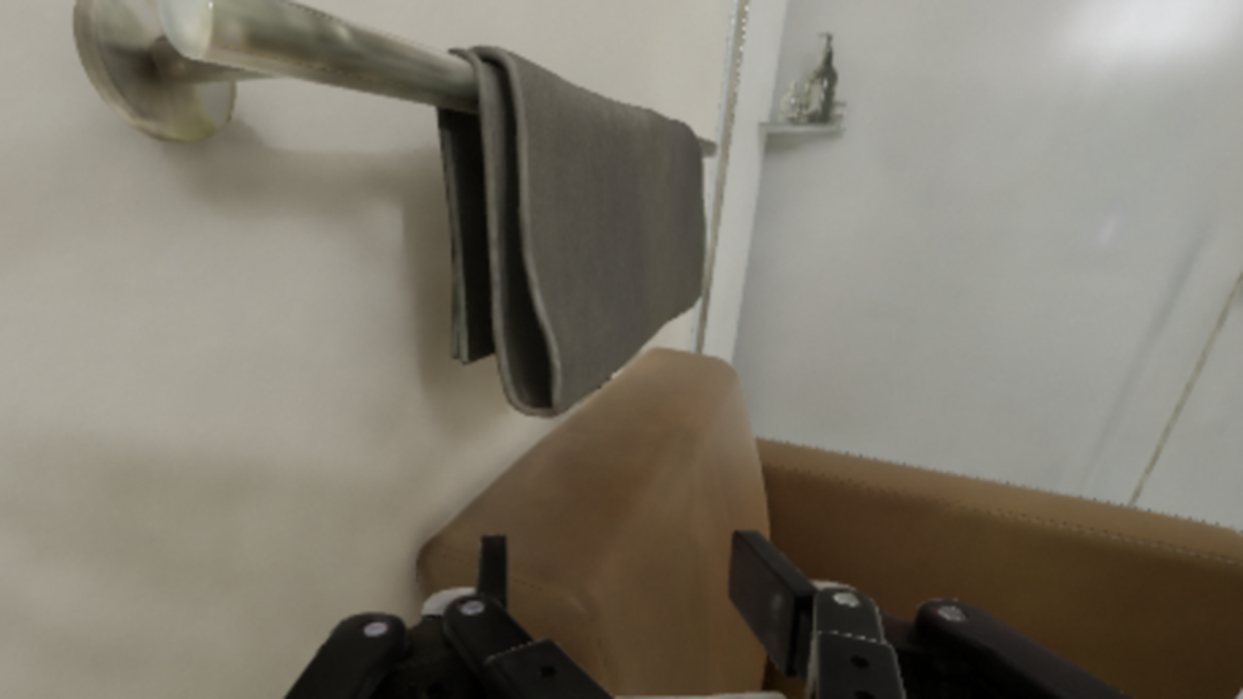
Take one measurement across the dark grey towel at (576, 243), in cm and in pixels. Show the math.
Real size ≈ 15.9 cm
Edge pixels: (566, 82), (587, 394)
Size in the image = √((587 - 566)² + (394 - 82)²) = 313 px
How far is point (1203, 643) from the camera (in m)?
0.679
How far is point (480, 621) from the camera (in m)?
0.111
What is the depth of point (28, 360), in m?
0.176
